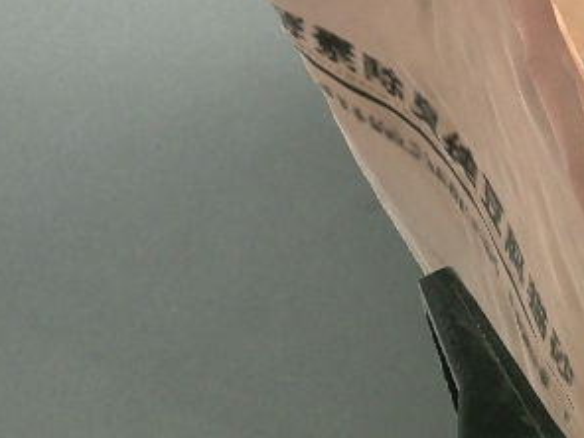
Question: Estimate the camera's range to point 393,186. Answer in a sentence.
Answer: I'd estimate 0.633 metres.

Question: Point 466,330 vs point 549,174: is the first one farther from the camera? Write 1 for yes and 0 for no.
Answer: 0

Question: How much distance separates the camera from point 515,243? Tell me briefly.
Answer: About 0.579 metres from the camera.

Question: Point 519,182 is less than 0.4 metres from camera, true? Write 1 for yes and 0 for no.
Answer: 0

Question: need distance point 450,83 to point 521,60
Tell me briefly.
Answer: About 0.057 metres.

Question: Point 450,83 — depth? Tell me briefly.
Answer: Somewhere near 0.578 metres.

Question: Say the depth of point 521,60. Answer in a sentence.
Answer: Point 521,60 sits about 0.522 metres away.

